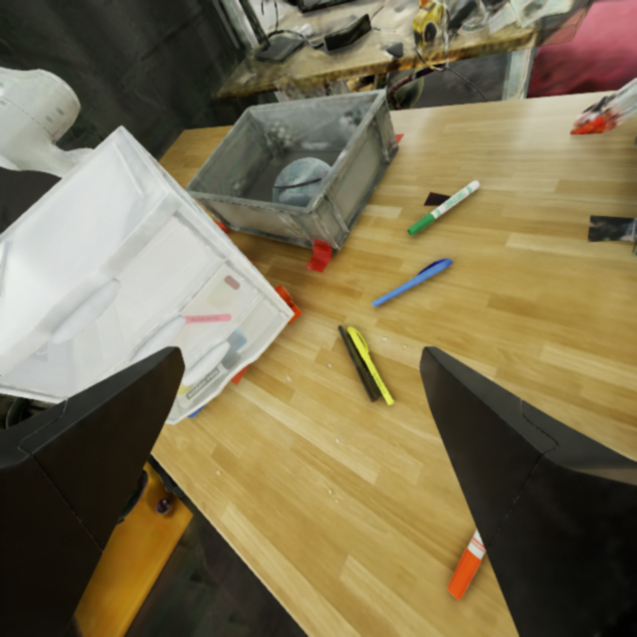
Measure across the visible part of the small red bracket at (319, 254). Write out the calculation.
Physical size ≈ 5.9 cm
Opposite edges: (316, 271), (323, 240)
Size in pixels = √((323 - 316)² + (271 - 240)²) = 32 px
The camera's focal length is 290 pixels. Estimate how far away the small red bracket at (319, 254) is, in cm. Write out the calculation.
Depth = focal length · physical size / size in pixels = 290 · 5.9 / 32 = 53.5 cm
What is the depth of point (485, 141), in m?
0.542
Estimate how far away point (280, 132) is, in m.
0.753
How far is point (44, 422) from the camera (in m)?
0.063
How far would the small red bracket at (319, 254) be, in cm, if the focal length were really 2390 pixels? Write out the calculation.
Depth = focal length · physical size / size in pixels = 2390 · 5.9 / 32 = 440.7 cm
